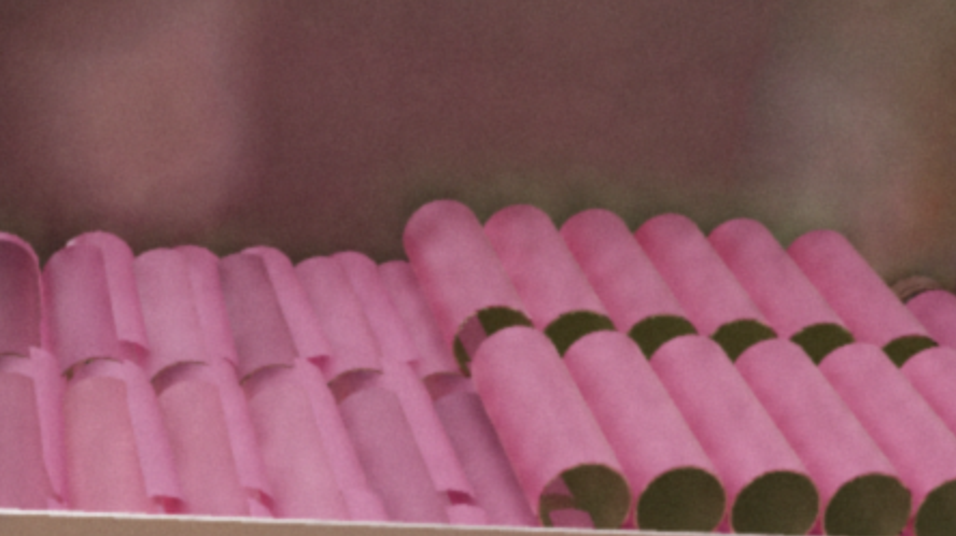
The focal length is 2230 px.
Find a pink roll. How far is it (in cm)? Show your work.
Pixel: (511, 392)
Endpoints: (506, 454), (591, 414)
Size in pixels = √((591 - 506)² + (454 - 414)²) = 94 px
Real size ≈ 5.3 cm
Depth = focal length · real size / size in pixels = 2230 · 5.3 / 94 = 125.7 cm
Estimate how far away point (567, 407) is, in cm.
123.3
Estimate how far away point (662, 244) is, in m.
1.484
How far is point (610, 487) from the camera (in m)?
1.228
